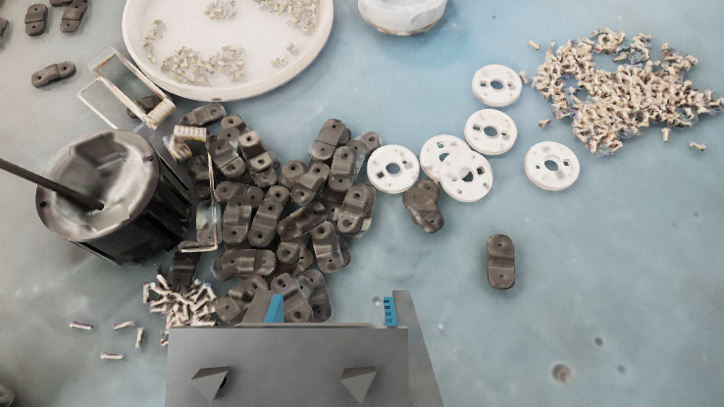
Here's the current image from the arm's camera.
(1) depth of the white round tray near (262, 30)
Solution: 25.9 centimeters.
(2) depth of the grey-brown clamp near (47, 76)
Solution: 24.7 centimeters.
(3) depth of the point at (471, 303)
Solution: 19.8 centimeters.
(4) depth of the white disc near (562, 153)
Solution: 22.2 centimeters.
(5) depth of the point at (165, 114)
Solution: 22.7 centimeters.
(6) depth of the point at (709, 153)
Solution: 22.4 centimeters.
